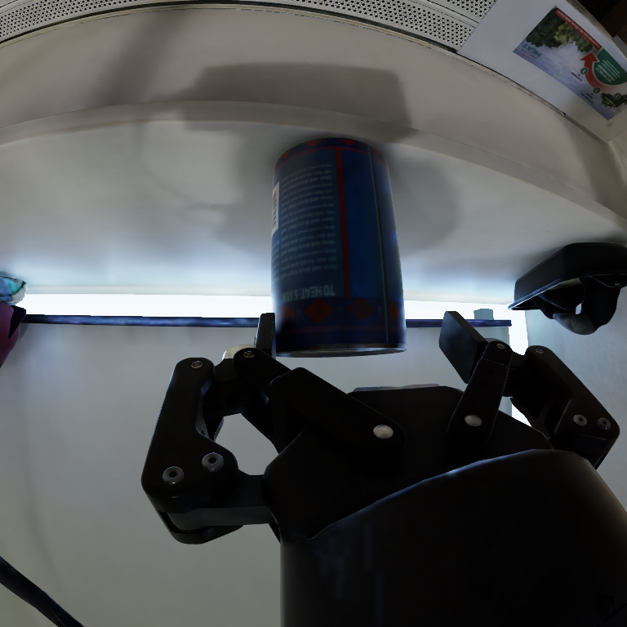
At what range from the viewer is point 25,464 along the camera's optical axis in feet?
1.18

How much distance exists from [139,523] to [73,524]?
0.14m

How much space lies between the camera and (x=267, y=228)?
0.28 metres

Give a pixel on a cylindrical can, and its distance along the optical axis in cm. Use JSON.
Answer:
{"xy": [338, 297], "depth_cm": 14.2}

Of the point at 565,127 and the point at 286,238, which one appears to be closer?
the point at 286,238

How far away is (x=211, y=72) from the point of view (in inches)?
6.62

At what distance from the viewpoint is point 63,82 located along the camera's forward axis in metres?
0.14

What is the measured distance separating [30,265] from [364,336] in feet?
1.40

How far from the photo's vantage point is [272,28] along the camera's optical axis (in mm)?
189

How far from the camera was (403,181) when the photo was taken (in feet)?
0.67

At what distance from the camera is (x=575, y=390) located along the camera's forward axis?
0.09 meters

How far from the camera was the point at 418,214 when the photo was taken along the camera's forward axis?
25.1 cm

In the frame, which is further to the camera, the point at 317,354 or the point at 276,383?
the point at 317,354

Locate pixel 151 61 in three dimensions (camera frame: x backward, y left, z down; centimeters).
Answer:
(-16.0, 11.5, -17.9)

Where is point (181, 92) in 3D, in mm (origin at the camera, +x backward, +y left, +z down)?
(-161, 84, -140)

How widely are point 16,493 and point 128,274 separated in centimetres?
47.5

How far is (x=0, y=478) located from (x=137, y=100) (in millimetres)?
660

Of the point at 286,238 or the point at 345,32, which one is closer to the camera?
the point at 286,238
